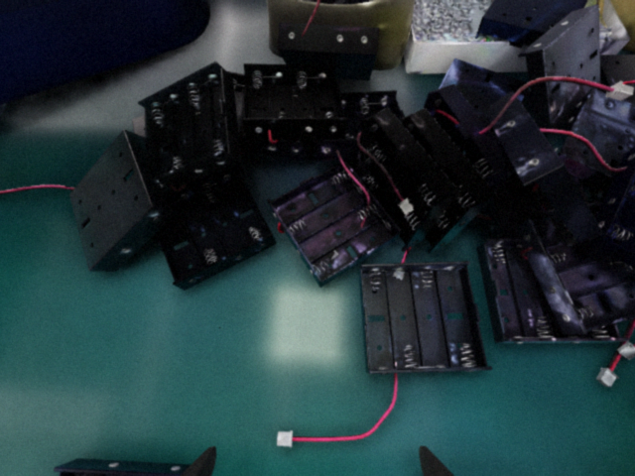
Query: What's the range from the camera to the black battery holder @ (105, 231)?
Result: about 7.2 inches
Query: What's the range from the camera to the piled battery holder @ (234, 245)?
Result: about 8.0 inches
Query: What's the range from the camera to the point at (186, 227)?
Result: about 8.1 inches
Query: What's the range from the camera to the point at (258, 454)?
Result: about 6.4 inches
